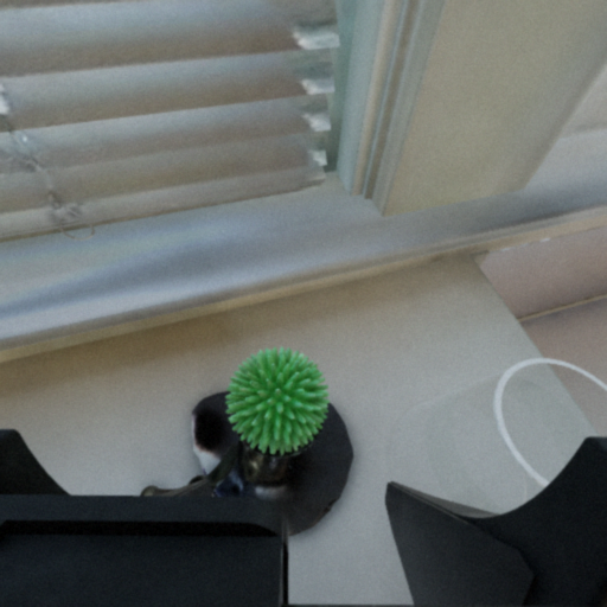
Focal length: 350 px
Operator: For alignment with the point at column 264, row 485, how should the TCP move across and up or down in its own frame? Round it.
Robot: Left by 2 centimetres, down by 5 centimetres
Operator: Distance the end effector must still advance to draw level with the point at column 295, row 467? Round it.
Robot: 5 centimetres
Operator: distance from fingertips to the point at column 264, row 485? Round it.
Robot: 6 centimetres
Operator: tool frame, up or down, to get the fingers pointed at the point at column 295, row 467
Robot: Down
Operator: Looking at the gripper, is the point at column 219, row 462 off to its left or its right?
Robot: Left
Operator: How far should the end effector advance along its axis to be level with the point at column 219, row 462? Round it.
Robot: 5 centimetres
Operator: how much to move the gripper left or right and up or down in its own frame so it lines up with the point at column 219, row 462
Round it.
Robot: Left by 5 centimetres, down by 3 centimetres
